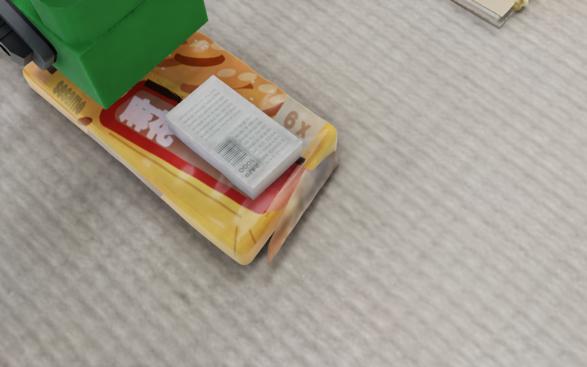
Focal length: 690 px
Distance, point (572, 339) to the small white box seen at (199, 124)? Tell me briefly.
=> Straight line: 0.184 m.
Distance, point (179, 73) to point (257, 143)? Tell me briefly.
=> Straight line: 0.063 m.
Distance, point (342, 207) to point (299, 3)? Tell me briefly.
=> Straight line: 0.122 m.
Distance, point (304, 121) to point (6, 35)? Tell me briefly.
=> Straight line: 0.131 m.
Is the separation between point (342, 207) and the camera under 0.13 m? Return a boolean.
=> False
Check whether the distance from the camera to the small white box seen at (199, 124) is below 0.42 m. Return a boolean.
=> True
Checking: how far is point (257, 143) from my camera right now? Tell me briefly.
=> The depth is 0.298 m.
